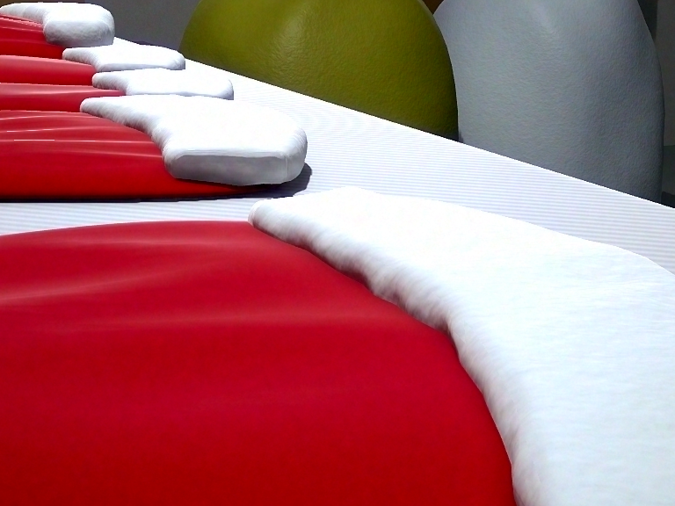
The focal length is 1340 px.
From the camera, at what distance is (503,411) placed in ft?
0.693

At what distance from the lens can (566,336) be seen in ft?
0.769

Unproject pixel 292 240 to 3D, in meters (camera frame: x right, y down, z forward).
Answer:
(-0.012, -0.003, 0.344)

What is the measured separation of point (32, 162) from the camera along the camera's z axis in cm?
47.3

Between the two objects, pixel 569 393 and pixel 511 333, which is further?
pixel 511 333

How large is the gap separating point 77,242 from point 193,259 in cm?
3.2

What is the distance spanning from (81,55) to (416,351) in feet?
2.199

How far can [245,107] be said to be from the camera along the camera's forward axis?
22.44 inches

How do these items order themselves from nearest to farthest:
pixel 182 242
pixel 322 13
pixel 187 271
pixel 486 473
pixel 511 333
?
pixel 486 473 → pixel 511 333 → pixel 187 271 → pixel 182 242 → pixel 322 13

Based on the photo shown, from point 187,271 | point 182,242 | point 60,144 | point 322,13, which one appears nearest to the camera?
point 187,271

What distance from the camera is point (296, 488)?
0.612 ft

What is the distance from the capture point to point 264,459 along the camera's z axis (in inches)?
7.63

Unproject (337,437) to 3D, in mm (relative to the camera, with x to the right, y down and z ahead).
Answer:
(0, 28, 203)

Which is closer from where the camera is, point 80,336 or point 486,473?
point 486,473

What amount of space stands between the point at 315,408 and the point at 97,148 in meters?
0.304

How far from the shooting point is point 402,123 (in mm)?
2479

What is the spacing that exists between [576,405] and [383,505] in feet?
0.115

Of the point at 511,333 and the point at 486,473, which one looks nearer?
the point at 486,473

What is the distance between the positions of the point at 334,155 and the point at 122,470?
37.4 cm

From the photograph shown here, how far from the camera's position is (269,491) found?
186 mm

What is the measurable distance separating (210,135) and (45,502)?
317mm

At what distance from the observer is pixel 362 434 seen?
0.204 meters

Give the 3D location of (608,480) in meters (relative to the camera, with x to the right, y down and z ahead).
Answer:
(0.035, 0.030, 0.175)
